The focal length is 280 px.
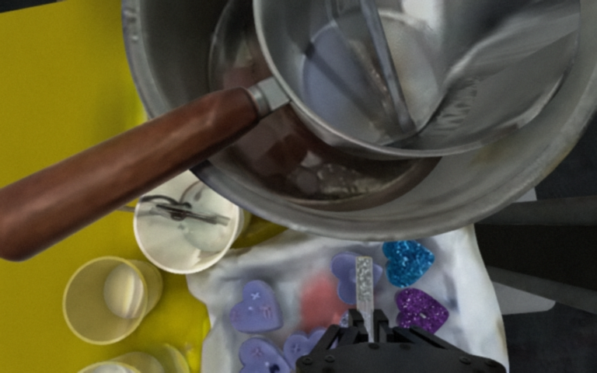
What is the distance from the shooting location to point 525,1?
0.107m

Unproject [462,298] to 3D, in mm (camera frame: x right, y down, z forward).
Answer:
(119, 81, 203)

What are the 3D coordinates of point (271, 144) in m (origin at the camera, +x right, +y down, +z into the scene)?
(-0.014, -0.022, 0.148)

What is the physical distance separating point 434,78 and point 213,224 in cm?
18.0

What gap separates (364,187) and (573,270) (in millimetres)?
474

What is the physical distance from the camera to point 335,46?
0.150 meters

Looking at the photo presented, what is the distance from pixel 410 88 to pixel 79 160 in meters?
0.146

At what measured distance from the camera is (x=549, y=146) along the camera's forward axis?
8.1 centimetres

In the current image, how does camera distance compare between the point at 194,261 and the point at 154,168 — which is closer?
the point at 154,168

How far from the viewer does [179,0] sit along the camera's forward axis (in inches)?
4.34

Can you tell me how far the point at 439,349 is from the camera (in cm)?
13.3

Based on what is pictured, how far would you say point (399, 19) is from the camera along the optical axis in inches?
6.01

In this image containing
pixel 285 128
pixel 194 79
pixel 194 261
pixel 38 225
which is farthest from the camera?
pixel 194 261

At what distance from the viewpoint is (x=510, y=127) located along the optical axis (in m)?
0.087

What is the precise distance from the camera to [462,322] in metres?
0.200

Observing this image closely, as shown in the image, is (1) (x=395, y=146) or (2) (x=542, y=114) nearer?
(2) (x=542, y=114)

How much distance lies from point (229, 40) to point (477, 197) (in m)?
0.145

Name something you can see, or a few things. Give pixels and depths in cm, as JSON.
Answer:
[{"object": "blue glitter heart candle", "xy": [406, 264], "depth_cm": 20.5}, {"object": "small cup", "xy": [90, 295], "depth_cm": 20.2}, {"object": "decorated lilac heart", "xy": [257, 319], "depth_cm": 20.1}]
